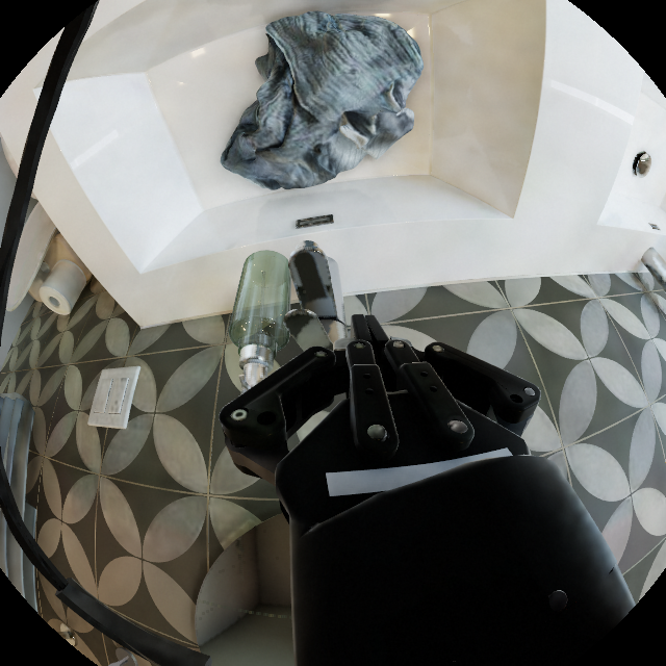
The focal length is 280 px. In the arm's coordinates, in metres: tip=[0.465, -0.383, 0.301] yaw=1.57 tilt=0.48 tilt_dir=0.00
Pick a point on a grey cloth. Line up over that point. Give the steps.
Grey cloth: at (324, 82)
Spot straight below the gripper: (334, 162)
Error right in the picture ≈ -0.018 m
Error up in the picture ≈ 0.114 m
Picture right, in the arm's axes = (cos(yaw), sin(yaw)) = (cos(1.57), sin(1.57)) = (0.001, 1.000)
Picture up, in the arm's axes = (-sin(yaw), cos(yaw)) = (-1.000, 0.001)
Move = error right × picture right + error up × picture up = -0.018 × (0.001, 1.000) + 0.114 × (-1.000, 0.001) = (-0.114, -0.018) m
Goal = tip + move = (0.465, -0.383) + (-0.114, -0.018) = (0.351, -0.401) m
Distance to move = √((-0.114)² + (-0.018)²) = 0.115 m
Already lined up (within 0.02 m)? 0.115 ≥ 0.02, so no
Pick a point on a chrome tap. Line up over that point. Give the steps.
Chrome tap: at (314, 265)
Spot straight below the gripper: (334, 162)
Error right in the picture ≈ -0.028 m
Error up in the picture ≈ -0.028 m
Picture right, in the arm's axes = (cos(yaw), sin(yaw)) = (cos(1.57), sin(1.57)) = (0.001, 1.000)
Picture up, in the arm's axes = (-sin(yaw), cos(yaw)) = (-1.000, 0.001)
Move = error right × picture right + error up × picture up = -0.028 × (0.001, 1.000) + (-0.028) × (-1.000, 0.001) = (0.028, -0.028) m
Goal = tip + move = (0.465, -0.383) + (0.028, -0.028) = (0.493, -0.411) m
Distance to move = √(0.028² + (-0.028)²) = 0.040 m
Already lined up (within 0.02 m)? 0.040 ≥ 0.02, so no
